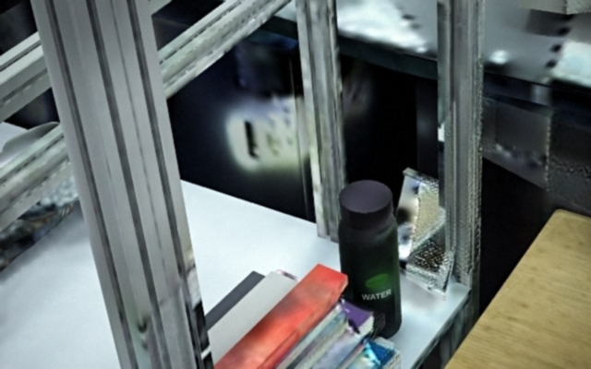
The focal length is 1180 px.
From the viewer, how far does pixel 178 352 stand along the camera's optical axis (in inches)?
41.59

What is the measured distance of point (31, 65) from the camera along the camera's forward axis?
3.666ft

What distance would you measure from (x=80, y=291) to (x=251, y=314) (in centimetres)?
39.6

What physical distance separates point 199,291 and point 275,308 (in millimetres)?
371

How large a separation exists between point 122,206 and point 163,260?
0.09 meters

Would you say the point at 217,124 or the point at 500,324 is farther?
the point at 217,124

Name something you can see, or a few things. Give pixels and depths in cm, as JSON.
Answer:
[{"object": "book", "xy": [301, 303], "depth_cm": 142.4}]

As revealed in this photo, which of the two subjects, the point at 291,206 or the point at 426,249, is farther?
the point at 291,206

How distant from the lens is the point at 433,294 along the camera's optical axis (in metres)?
1.61

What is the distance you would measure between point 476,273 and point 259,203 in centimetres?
109.3

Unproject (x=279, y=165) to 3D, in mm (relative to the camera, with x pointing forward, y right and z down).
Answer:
(2632, -36, -42)

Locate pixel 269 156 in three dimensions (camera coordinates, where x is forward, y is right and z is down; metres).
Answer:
(2.633, -0.059, -0.063)

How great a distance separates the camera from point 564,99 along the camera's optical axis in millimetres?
2063

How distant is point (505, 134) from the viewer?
223.0 cm

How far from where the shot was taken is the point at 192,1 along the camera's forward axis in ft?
8.15

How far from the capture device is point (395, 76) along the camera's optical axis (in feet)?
9.43

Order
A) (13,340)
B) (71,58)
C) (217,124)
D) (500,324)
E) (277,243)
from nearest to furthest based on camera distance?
(71,58) < (500,324) < (13,340) < (277,243) < (217,124)

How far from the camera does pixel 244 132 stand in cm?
263.5
